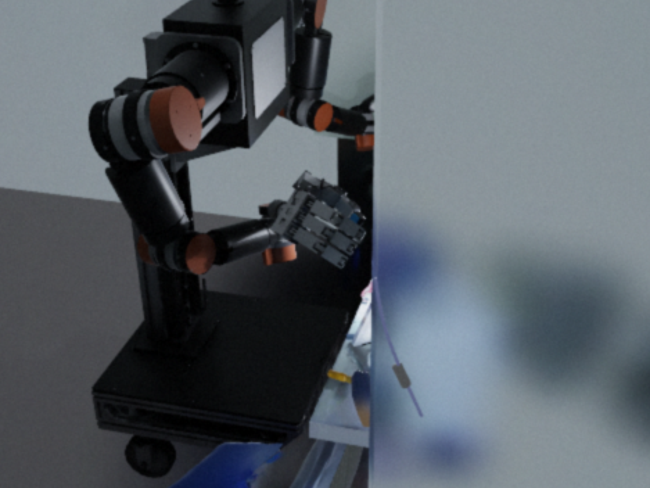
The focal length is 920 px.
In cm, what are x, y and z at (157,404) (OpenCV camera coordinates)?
(-43.0, 41.1, 238.6)

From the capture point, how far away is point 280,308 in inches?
107.57

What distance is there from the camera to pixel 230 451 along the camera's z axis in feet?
7.12

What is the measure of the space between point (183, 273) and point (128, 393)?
1.116 feet

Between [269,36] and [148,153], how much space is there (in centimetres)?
52.1

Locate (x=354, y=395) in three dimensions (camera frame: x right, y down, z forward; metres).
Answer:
(0.053, 0.278, 1.691)

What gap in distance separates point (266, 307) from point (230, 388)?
0.39 metres

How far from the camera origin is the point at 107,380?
8.041 ft

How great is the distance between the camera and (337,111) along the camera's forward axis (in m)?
2.64

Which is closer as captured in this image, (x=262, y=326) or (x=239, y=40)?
(x=239, y=40)

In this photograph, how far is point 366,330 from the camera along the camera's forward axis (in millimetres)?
1833

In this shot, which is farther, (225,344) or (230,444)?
(225,344)

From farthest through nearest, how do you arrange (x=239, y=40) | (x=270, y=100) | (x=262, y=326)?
1. (x=262, y=326)
2. (x=270, y=100)
3. (x=239, y=40)

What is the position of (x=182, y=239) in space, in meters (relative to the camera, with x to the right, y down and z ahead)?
(-0.290, -0.010, 1.891)

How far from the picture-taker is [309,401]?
2383 millimetres

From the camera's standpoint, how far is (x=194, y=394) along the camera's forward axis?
7.857 ft

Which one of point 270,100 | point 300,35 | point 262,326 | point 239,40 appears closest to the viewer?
point 239,40

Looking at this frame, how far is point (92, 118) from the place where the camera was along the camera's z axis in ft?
5.68

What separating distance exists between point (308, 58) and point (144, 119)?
912 millimetres

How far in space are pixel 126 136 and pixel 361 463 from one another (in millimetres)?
967

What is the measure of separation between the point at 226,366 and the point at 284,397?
208 mm

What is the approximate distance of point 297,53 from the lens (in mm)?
2518

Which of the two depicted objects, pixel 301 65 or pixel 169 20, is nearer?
pixel 169 20
